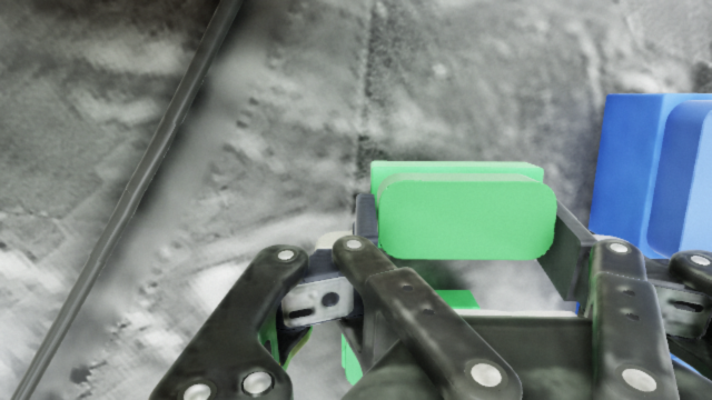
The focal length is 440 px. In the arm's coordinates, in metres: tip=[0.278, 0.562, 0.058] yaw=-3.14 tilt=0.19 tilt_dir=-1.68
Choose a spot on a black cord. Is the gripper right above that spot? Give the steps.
Black cord: at (111, 231)
Where the gripper would land: (436, 194)
Error right in the picture: about -0.146 m
Error up in the picture: about -0.015 m
Picture right, in the arm's axes = (cos(yaw), sin(yaw)) = (cos(-3.14), sin(-3.14)) = (-1.000, -0.002)
Picture up, in the arm's axes = (-sin(yaw), cos(yaw)) = (0.002, -1.000)
Move = error right * picture right + error up * picture up = -0.146 * (-1.000, -0.002) + (-0.015) * (0.002, -1.000) = (0.146, 0.015) m
Goal = tip + move = (0.278, 0.562) + (0.146, 0.015) = (0.424, 0.577) m
Distance to move = sqrt(0.146^2 + 0.015^2) = 0.147 m
Lined up (within 0.02 m)? 0.147 >= 0.02, so no
